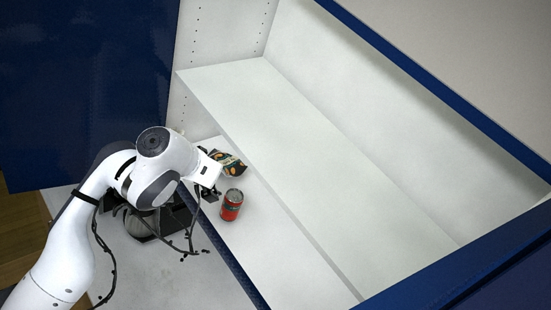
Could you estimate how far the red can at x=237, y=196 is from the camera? approximately 111.6 centimeters
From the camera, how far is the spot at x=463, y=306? approximately 53.1 centimeters
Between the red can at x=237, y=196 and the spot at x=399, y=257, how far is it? approximately 48.6 centimeters
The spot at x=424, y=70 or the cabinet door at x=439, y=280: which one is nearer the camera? the cabinet door at x=439, y=280
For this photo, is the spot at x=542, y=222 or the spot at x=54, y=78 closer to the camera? the spot at x=542, y=222
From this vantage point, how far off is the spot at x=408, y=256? approximately 83.9 centimeters
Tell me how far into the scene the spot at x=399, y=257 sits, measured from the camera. approximately 83.0 centimeters
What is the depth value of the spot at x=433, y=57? approximately 49.0 centimeters
